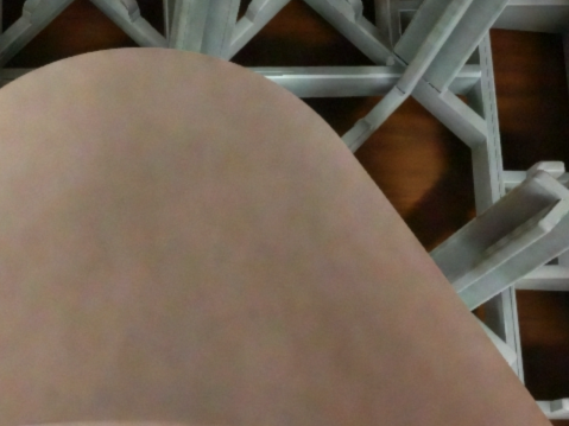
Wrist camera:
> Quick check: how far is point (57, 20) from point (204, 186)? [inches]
About 8.4 inches.
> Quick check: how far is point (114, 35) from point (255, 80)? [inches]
About 6.7 inches.
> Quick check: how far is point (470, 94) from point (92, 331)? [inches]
About 9.1 inches.
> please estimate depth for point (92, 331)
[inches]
About 2.4 inches.
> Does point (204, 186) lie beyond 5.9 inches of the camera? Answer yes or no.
No.
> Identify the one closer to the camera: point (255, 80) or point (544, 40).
Point (255, 80).
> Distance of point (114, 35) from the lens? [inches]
About 11.2 inches.
